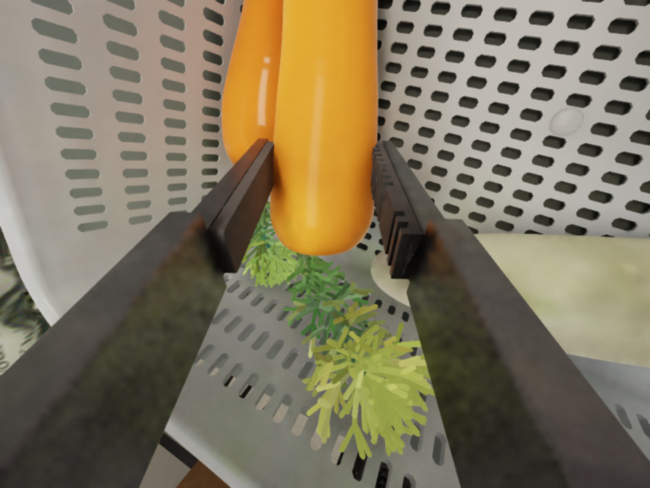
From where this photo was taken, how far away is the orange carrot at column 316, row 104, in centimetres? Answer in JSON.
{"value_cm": 7.5}

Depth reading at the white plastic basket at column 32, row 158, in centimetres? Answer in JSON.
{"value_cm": 8.3}

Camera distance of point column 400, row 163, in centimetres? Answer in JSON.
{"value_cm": 7.3}

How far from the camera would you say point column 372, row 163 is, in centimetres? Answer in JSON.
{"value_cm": 8.3}

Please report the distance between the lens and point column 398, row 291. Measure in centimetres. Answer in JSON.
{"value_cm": 10.5}

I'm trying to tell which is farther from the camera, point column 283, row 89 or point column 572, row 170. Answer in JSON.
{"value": "point column 572, row 170"}

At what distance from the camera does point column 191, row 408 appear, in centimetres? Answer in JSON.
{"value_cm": 8.4}

